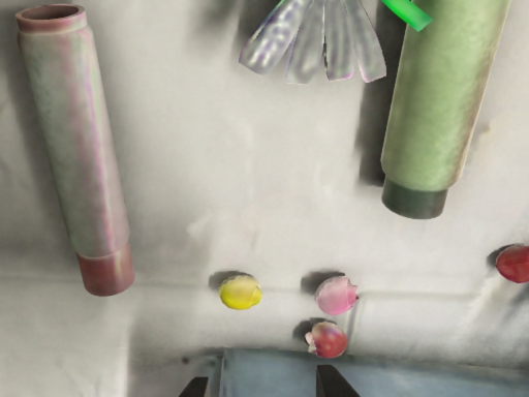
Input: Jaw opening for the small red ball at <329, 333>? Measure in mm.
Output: 10 millimetres
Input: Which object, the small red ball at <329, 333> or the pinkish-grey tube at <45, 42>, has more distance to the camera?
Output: the small red ball
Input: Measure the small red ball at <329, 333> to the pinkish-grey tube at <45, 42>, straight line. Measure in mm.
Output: 94 millimetres
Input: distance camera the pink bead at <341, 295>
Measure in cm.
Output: 13.6 centimetres
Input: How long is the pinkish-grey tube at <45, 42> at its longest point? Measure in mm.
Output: 61 millimetres
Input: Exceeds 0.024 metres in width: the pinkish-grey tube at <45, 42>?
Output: no
